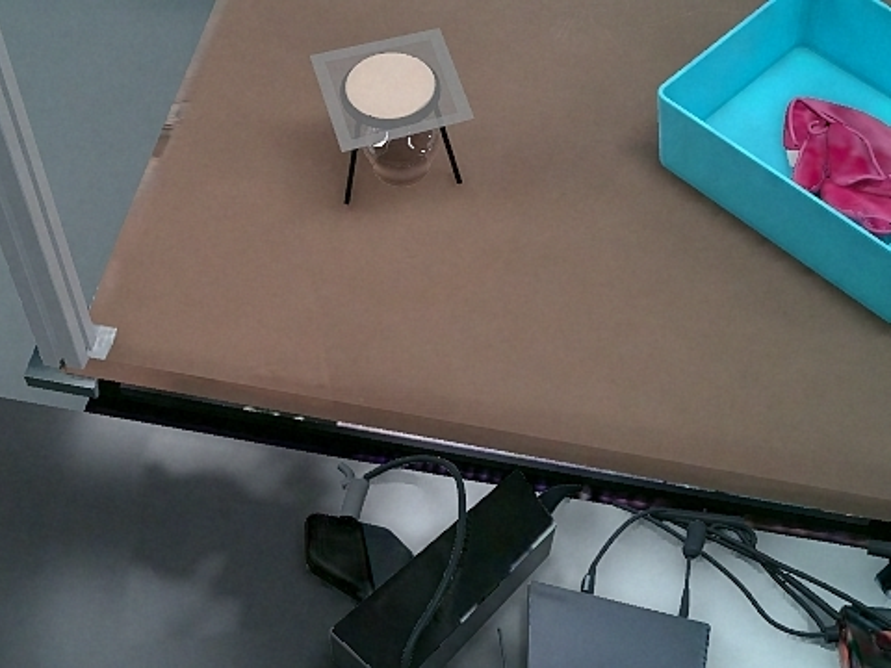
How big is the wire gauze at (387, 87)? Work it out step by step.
Physical size: about 12.6 cm
Edge pixels: (326, 103), (456, 71)
Apparent size = sqrt((456 - 326)^2 + (103 - 71)^2) = 134 px
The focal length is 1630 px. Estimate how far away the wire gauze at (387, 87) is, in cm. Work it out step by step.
Distance from the camera = focal length * physical size / apparent size = 1630 * 12.6 / 134 = 153.3 cm
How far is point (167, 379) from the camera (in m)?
1.490
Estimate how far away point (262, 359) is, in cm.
150.4
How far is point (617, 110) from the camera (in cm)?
164.6
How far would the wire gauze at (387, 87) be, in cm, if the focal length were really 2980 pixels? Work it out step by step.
Distance from the camera = focal length * physical size / apparent size = 2980 * 12.6 / 134 = 280.2 cm
